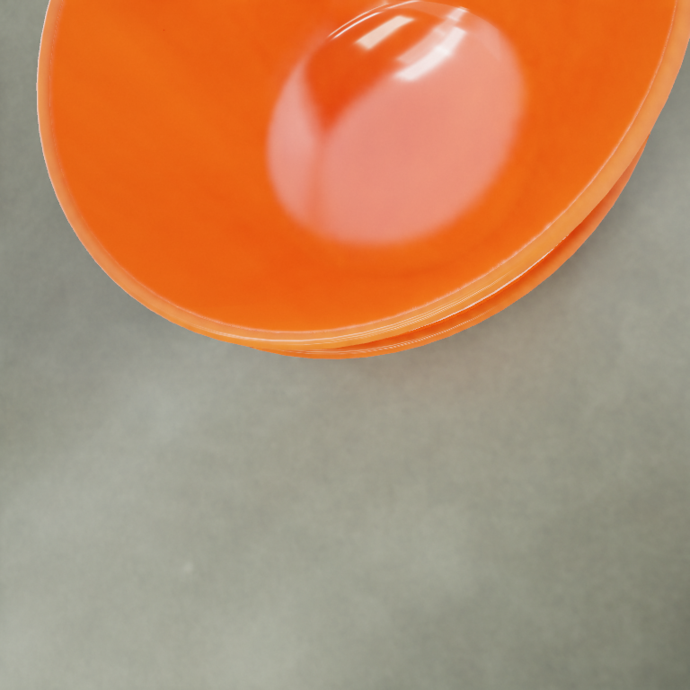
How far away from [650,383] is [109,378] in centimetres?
14.9

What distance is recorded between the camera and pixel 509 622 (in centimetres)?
17.2

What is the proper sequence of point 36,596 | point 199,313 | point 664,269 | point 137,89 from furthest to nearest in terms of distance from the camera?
point 36,596 > point 664,269 > point 137,89 > point 199,313

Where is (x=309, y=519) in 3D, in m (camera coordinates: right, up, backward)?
(-0.010, -0.047, -0.187)

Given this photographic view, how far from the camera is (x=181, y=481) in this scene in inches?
7.77

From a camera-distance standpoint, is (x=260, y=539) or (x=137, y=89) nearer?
(x=137, y=89)

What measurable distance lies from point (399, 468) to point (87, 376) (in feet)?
0.318

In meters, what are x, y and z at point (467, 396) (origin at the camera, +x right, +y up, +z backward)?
(0.032, -0.013, -0.181)

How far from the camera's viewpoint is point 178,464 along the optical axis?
0.650ft

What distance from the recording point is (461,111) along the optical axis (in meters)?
0.168

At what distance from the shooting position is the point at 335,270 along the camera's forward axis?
0.538 feet

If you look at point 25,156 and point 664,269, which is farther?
point 25,156

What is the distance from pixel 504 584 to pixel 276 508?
0.062 meters

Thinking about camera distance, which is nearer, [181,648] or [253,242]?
[253,242]

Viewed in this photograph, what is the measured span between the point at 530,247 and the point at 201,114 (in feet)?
0.326

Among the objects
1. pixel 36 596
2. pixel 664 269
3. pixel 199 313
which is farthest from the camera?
pixel 36 596

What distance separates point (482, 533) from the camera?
6.94 inches

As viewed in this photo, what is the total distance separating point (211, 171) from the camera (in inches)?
6.52

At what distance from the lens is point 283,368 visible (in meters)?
0.194

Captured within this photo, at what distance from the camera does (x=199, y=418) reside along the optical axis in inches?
7.80

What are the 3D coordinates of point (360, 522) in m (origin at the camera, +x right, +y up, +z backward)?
(0.004, -0.047, -0.184)

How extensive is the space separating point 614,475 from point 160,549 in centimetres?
12.3

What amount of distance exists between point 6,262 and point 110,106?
3.76 inches
